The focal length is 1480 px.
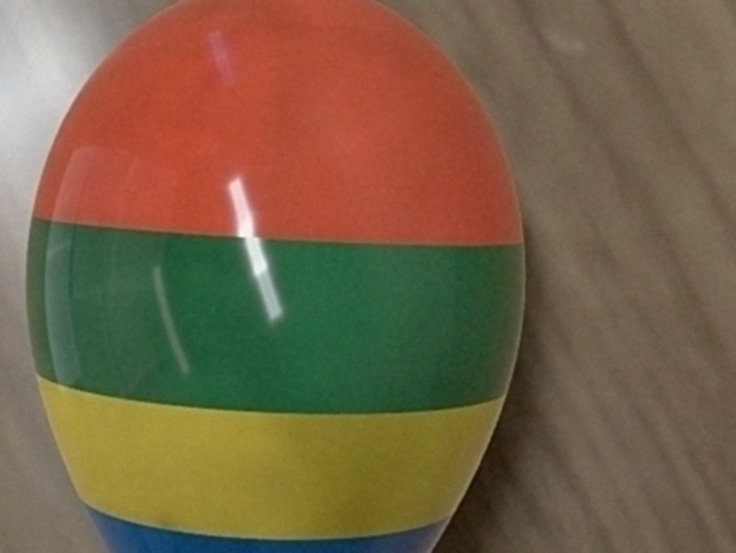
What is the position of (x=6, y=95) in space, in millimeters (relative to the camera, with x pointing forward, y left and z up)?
(208, 50, 25)

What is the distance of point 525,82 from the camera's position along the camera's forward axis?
0.688 ft

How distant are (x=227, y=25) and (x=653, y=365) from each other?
0.08 meters

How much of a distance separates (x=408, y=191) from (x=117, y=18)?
0.07m

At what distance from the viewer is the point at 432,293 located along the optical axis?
6.04 inches

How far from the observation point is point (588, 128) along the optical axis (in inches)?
8.25

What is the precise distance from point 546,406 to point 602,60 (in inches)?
1.95

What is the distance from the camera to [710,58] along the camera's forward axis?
0.21 meters

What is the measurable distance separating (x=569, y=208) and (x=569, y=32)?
0.081ft

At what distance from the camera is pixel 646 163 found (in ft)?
0.69

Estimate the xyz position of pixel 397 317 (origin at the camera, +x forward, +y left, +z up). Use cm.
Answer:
(15.1, -0.3, -0.4)

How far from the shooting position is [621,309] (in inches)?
8.18

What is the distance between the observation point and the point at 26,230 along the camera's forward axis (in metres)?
0.21

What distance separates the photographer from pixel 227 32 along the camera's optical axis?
0.516ft

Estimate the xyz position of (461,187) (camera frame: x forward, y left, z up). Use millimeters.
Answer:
(157, -10, 9)

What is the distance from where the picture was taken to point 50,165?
6.49 inches
